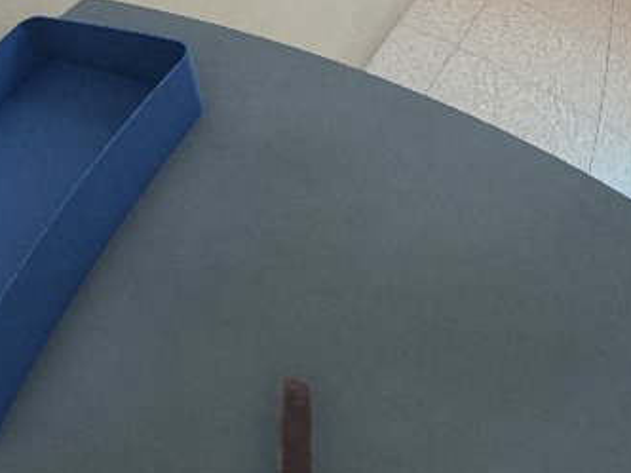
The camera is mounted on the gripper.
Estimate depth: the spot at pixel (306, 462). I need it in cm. 10.7
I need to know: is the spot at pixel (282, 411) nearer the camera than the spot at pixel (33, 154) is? yes
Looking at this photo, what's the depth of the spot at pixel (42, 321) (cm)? 14.8
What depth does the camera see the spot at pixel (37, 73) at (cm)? 22.7
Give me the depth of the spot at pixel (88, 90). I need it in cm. 21.8
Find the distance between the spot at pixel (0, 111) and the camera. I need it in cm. 21.2
